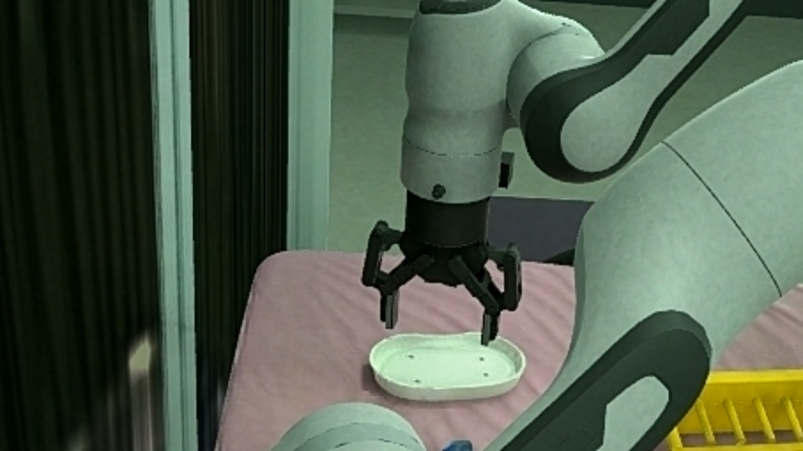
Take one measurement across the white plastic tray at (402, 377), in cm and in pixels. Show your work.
Actual span ≈ 16.4 cm
Edge pixels: (373, 369), (524, 364)
Span in the image = sqrt((524 - 373)^2 + (369 - 364)^2) = 151 px
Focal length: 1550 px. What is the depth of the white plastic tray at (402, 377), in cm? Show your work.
Distance = focal length * actual span / span in the image = 1550 * 16.4 / 151 = 168.3 cm
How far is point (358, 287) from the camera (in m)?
1.83
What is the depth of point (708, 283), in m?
0.82
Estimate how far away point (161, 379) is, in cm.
215.3
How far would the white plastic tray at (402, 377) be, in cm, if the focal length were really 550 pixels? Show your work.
Distance = focal length * actual span / span in the image = 550 * 16.4 / 151 = 59.7 cm
